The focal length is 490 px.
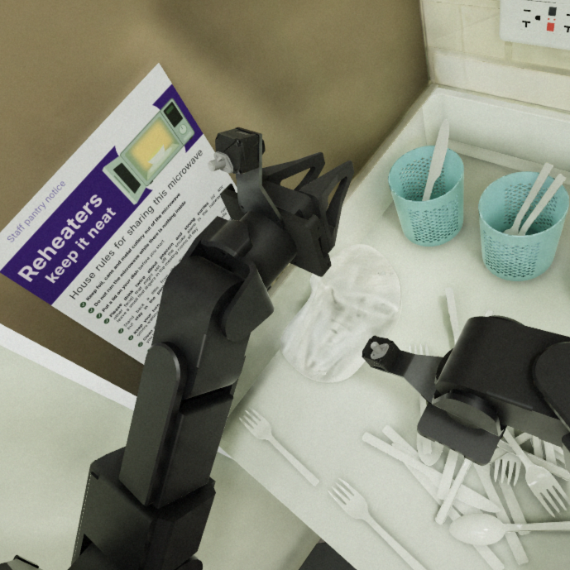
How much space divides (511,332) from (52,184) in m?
0.356

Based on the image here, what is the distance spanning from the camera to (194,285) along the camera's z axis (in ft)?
1.260

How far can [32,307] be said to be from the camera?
16.13 inches

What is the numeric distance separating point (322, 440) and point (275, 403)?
0.084 metres

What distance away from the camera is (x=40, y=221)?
0.385 m

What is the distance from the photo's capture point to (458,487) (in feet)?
1.750

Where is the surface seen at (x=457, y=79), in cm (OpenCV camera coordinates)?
(23.3, -27.8, 69.6)

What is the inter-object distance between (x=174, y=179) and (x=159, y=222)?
4.3 cm

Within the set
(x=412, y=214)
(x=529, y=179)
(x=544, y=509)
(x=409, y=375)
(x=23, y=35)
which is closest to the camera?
(x=23, y=35)

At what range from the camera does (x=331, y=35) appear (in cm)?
54.4

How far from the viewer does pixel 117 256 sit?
1.478 feet

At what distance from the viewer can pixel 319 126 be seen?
1.944 ft

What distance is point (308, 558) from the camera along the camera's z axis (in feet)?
3.691

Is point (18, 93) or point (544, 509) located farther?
point (544, 509)

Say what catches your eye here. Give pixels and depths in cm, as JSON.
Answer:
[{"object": "white wall socket", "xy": [553, 0], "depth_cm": 52.6}]

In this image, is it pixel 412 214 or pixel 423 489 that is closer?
pixel 423 489

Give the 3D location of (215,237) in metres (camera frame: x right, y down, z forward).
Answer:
(-0.057, -0.039, 0.406)

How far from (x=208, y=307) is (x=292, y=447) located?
32.6 centimetres
